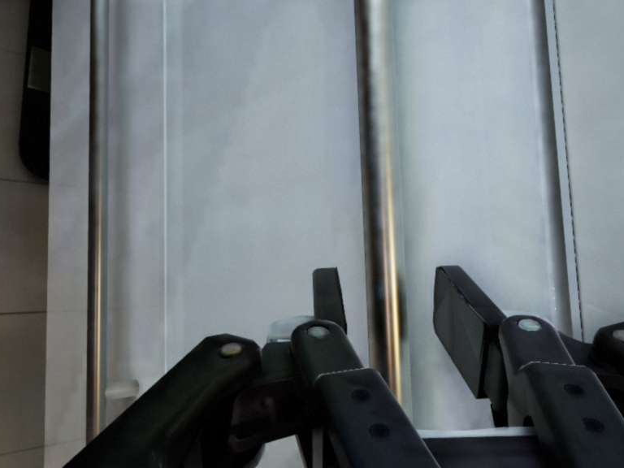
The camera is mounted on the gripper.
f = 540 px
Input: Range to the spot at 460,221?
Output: 0.178 metres.
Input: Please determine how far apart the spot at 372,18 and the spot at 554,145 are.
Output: 0.068 metres.
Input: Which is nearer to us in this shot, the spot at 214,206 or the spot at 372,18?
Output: The spot at 372,18.
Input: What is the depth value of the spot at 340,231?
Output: 0.220 metres.
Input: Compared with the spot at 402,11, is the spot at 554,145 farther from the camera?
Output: No.
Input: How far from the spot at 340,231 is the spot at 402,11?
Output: 0.086 metres.
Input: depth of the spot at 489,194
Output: 0.170 metres.
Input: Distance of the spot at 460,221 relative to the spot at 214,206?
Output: 0.154 metres.
